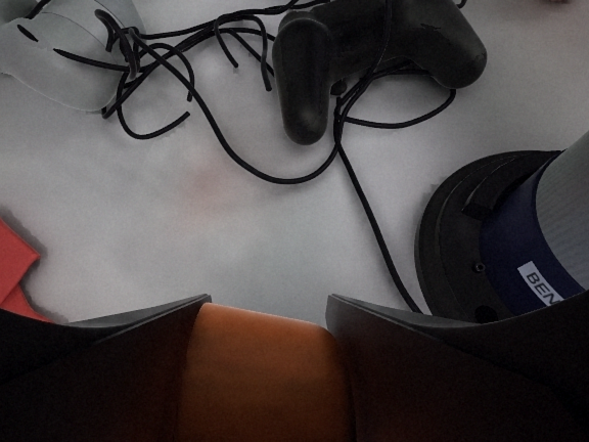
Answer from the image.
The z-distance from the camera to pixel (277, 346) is 8.2 centimeters.
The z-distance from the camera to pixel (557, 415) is 2.9 centimeters.
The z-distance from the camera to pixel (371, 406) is 7.4 centimeters.
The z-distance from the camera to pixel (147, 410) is 5.9 centimeters.
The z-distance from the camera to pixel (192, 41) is 28.6 centimeters.
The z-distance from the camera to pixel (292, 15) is 24.3 centimeters.
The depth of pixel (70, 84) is 23.2 centimeters.
